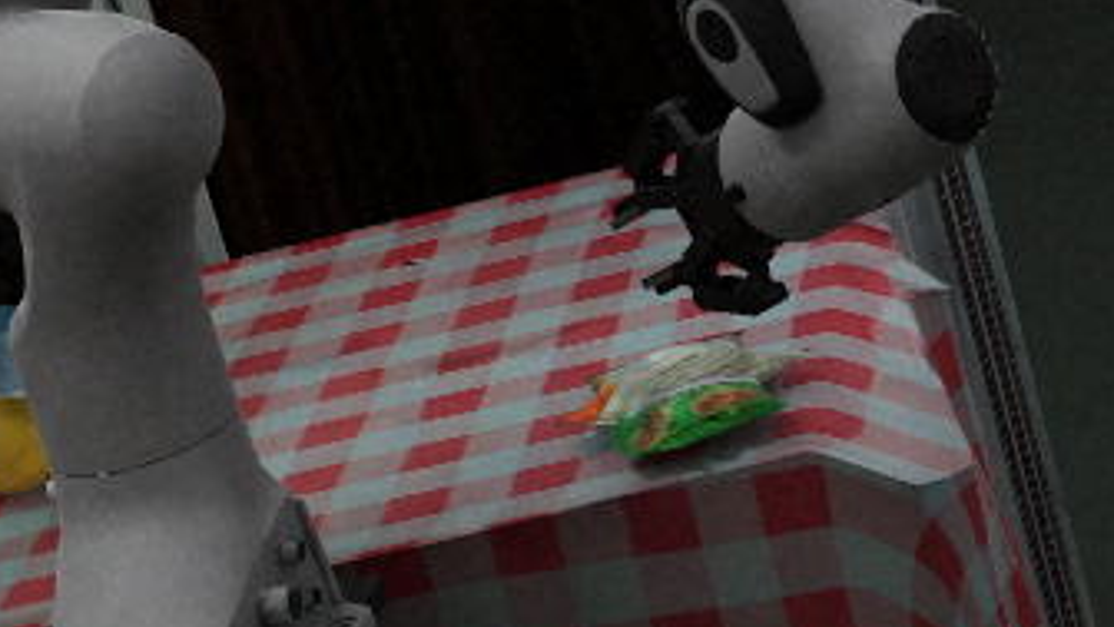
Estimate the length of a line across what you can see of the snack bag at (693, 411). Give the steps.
True span ≈ 9.5 cm
Endpoints: (613, 438), (765, 388)
Apparent span = √((765 - 613)² + (438 - 388)²) = 160 px
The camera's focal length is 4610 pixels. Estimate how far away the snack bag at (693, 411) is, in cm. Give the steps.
Distance from the camera = focal length · true span / apparent span = 4610 · 9.5 / 160 = 273.7 cm
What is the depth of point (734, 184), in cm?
254.4
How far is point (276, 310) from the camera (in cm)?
319.8
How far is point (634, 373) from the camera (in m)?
2.820
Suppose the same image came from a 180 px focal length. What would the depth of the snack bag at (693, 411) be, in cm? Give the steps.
Distance from the camera = focal length · true span / apparent span = 180 · 9.5 / 160 = 10.7 cm
